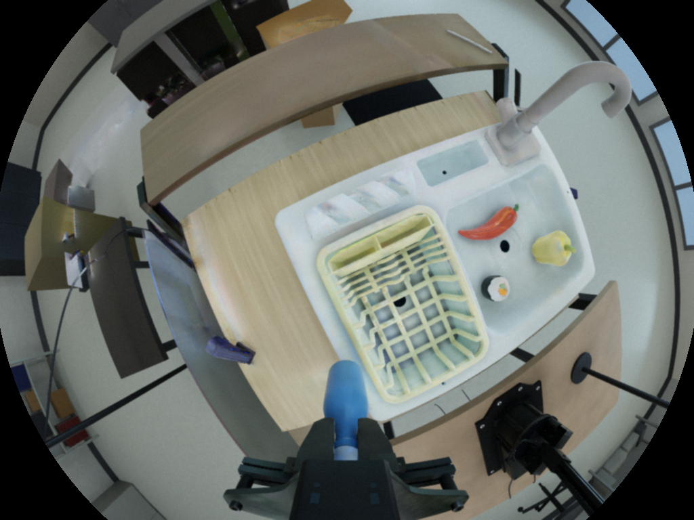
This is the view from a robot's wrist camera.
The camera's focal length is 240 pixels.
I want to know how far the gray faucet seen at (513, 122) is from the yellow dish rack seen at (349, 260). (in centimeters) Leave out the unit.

24.7

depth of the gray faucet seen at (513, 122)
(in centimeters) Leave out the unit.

19.2

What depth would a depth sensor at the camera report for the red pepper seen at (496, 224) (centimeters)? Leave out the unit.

27.3

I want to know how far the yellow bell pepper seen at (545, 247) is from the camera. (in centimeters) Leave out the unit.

25.3

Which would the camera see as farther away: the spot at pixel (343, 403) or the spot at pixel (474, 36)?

spot at pixel (474, 36)

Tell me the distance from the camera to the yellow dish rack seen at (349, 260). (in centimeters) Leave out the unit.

27.1

